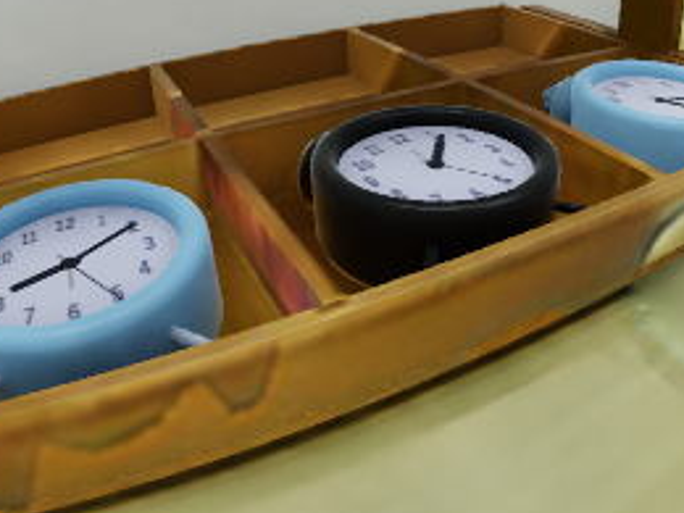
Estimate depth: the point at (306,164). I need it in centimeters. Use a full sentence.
Along the camera's viewing axis, the point at (306,164) is 23.5 cm out.
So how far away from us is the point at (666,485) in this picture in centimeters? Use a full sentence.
The point at (666,485) has a depth from the camera of 14.8 cm.
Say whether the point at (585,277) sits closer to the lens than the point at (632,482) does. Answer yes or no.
No
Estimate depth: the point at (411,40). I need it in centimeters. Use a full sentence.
Looking through the camera, the point at (411,40) is about 41.5 cm away.
